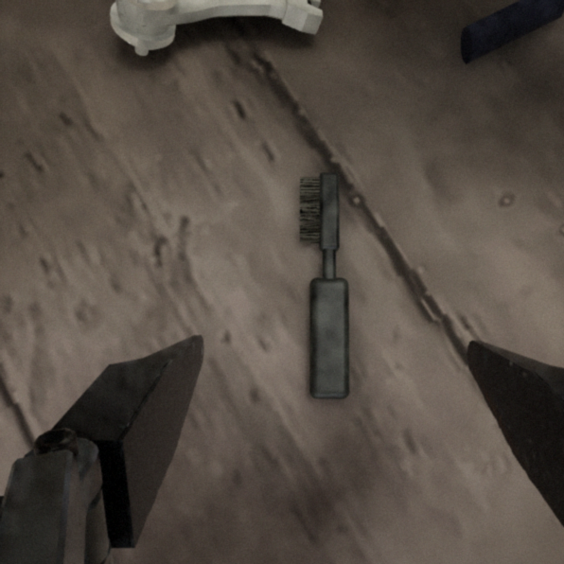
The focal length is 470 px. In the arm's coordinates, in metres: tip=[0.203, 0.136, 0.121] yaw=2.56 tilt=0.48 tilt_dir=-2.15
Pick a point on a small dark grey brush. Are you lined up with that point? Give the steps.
Small dark grey brush: pixel (328, 348)
Where the gripper would land: (322, 354)
Error right in the image ≈ 0.002 m
Error up in the image ≈ 0.002 m
Image right, in the arm's axes = (cos(yaw), sin(yaw)) = (cos(2.56), sin(2.56)) = (-0.836, 0.549)
Image up, in the arm's axes = (-sin(yaw), cos(yaw)) = (-0.549, -0.836)
Move = error right × image right + error up × image up = 0.002 × (-0.836, 0.549) + 0.002 × (-0.549, -0.836) = (-0.003, -0.001) m
Target = tip + move = (0.203, 0.136) + (-0.003, -0.001) = (0.200, 0.135) m
Length of the move = √((-0.003)² + (-0.001)²) = 0.003 m
Lined up (within 0.02 m)? 0.003 < 0.02, so yes
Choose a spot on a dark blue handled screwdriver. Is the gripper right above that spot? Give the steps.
Dark blue handled screwdriver: pixel (511, 27)
Where the gripper would land: (322, 354)
Error right in the image ≈ 0.086 m
Error up in the image ≈ 0.153 m
Image right, in the arm's axes = (cos(yaw), sin(yaw)) = (cos(2.56), sin(2.56)) = (-0.836, 0.549)
Image up, in the arm's axes = (-sin(yaw), cos(yaw)) = (-0.549, -0.836)
Move = error right × image right + error up × image up = 0.086 × (-0.836, 0.549) + 0.153 × (-0.549, -0.836) = (-0.156, -0.081) m
Target = tip + move = (0.203, 0.136) + (-0.156, -0.081) = (0.047, 0.055) m
Length of the move = √((-0.156)² + (-0.081)²) = 0.176 m
Lined up (within 0.02 m)? 0.176 ≥ 0.02, so no
